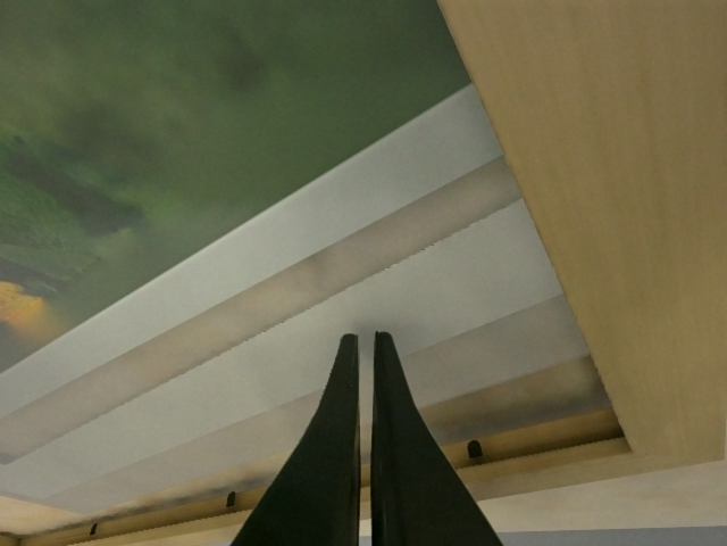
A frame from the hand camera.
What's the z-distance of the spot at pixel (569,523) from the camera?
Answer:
27.1 cm
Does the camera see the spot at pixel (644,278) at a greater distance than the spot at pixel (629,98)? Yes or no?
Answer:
yes
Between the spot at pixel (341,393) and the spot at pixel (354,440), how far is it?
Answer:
1.2 cm
